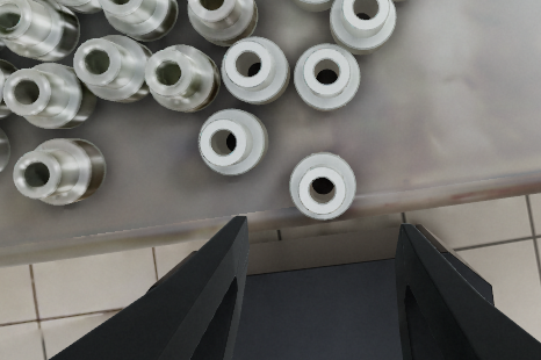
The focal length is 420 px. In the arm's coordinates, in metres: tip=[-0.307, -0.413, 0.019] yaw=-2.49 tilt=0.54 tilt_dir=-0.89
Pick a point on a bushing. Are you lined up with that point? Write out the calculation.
Bushing: pixel (24, 31)
Going straight down, the gripper lands at: (326, 193)
Error right in the image ≈ -0.127 m
Error up in the image ≈ 0.063 m
Image right, in the arm's axes = (cos(yaw), sin(yaw)) = (cos(-2.49), sin(-2.49)) = (-0.795, -0.606)
Image up, in the arm's axes = (-sin(yaw), cos(yaw)) = (0.606, -0.795)
Move = error right × image right + error up × image up = -0.127 × (-0.795, -0.606) + 0.063 × (0.606, -0.795) = (0.139, 0.027) m
New position = tip + move = (-0.307, -0.413) + (0.139, 0.027) = (-0.168, -0.386) m
Distance to move = √(0.139² + 0.027²) = 0.142 m
Lined up (within 0.02 m)? 0.142 ≥ 0.02, so no
